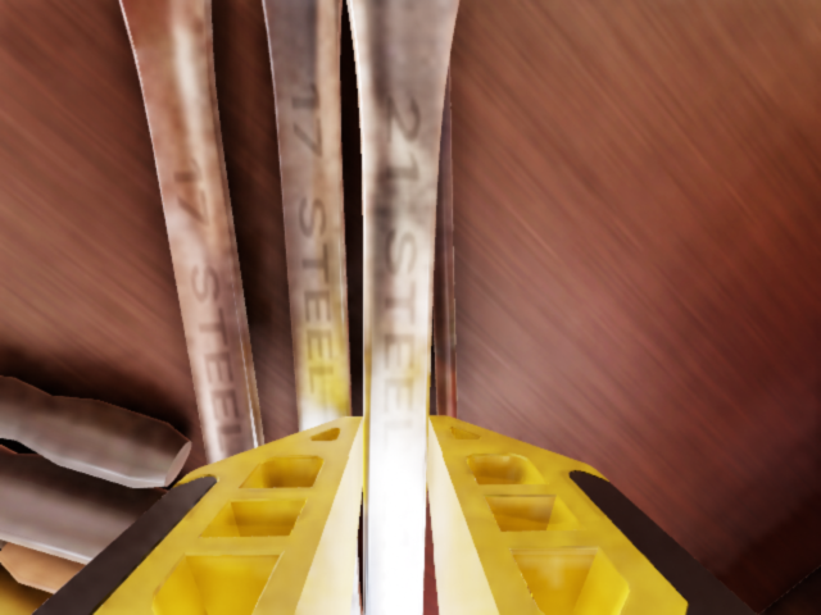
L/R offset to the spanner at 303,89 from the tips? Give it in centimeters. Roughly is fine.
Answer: Just about 2 cm to the left.
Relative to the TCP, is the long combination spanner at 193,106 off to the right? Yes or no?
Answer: No.
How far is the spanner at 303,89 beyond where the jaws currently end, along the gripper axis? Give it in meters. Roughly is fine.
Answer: Close to 0.03 m.
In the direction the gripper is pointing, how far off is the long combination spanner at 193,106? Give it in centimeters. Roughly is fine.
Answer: Around 2 cm forward.
